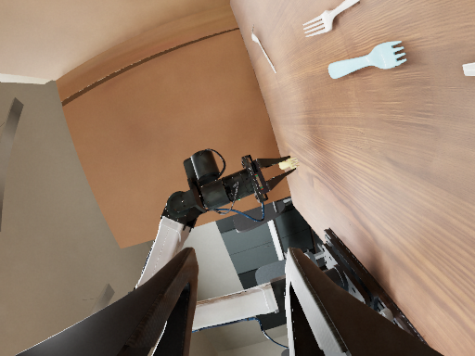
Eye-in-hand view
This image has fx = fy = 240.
Query: The white fork at 327,18 - right of the hand or not?
Result: Yes.
Query: If we only count the gripper's forward direction, how far is the light blue fork at 381,57 from the fingertips, in centimetres? No need to be exact. Tell me briefly.
Result: About 15 centimetres along the axis.
Query: State the lateral offset of the light blue fork at 381,57 with respect to the gripper tips. Measure in centimetres. No need to be exact. Tell me briefly.
Result: Looks like 14 centimetres right.
Query: How would you describe where pixel 404,265 is, relative to the fingers, on all three gripper axes, in centimetres? No need to be exact. Tell me briefly.
Result: That's 22 centimetres right, 14 centimetres down and 11 centimetres forward.
Query: Determine how far the end effector tips are from pixel 341,6. Measure in centimetres. No need to be exact. Tell me briefly.
Result: 26 centimetres from the fingertips.
Query: Under 60 centimetres from my fingertips to pixel 317,134?
Result: Yes.
Query: If the end effector travels 9 centimetres straight along where it's pointed, does it stop short of the white fork at 327,18?
Result: Yes.
